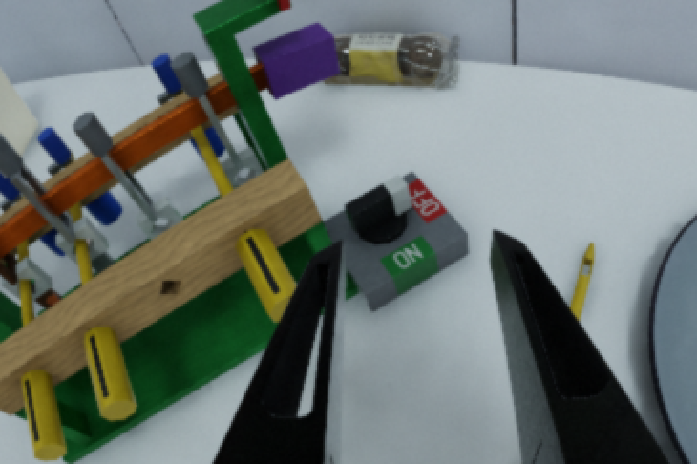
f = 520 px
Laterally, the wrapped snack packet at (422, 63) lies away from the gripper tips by 25 mm to the right.
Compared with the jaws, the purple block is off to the left.
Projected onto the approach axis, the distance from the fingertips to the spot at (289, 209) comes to 97 mm.
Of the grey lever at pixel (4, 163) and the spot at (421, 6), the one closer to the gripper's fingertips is the grey lever at pixel (4, 163).
